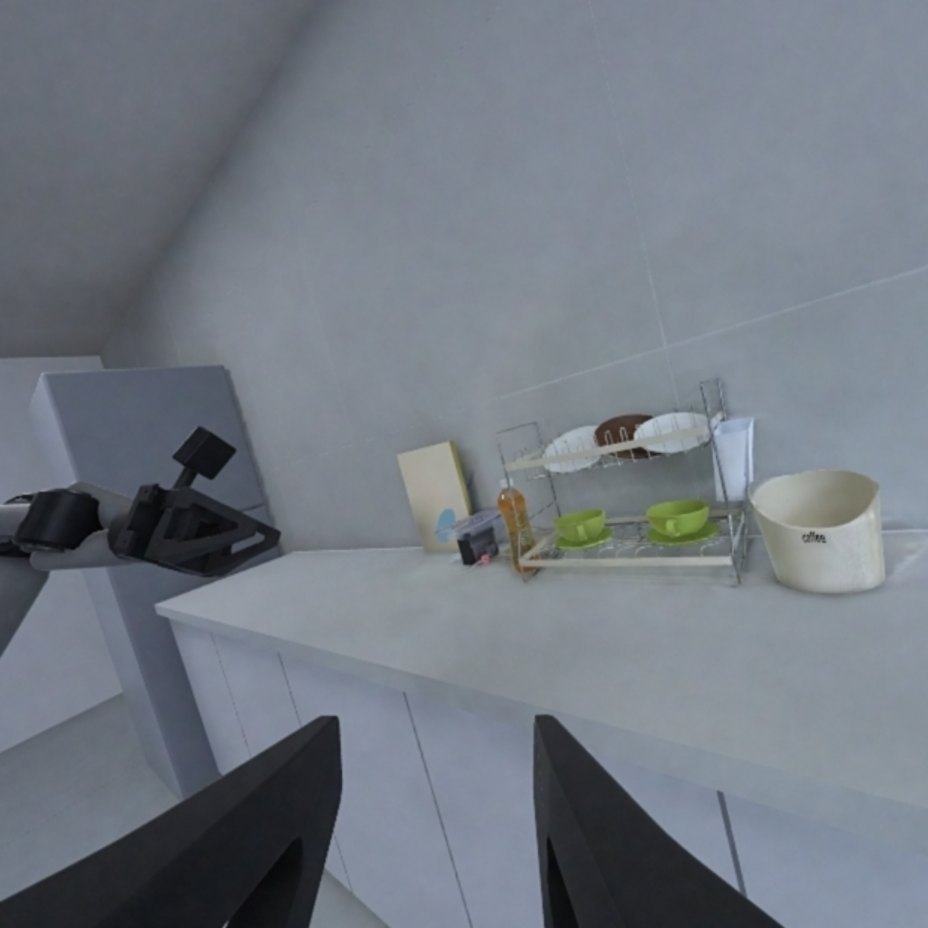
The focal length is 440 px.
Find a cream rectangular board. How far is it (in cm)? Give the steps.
Location: (429, 492)
Opposite edges: (424, 446), (452, 551)
Apparent size = sqrt((452 - 424)**2 + (551 - 446)**2) = 109 px
True size ~ 33.1 cm
Depth = focal length * true size / apparent size = 440 * 33.1 / 109 = 133.6 cm
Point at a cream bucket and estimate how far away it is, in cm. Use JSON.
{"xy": [831, 517], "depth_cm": 68.2}
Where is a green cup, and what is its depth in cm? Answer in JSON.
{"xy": [682, 517], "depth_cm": 76.1}
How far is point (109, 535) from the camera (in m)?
0.402
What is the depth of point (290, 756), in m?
0.052
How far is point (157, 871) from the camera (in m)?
0.032
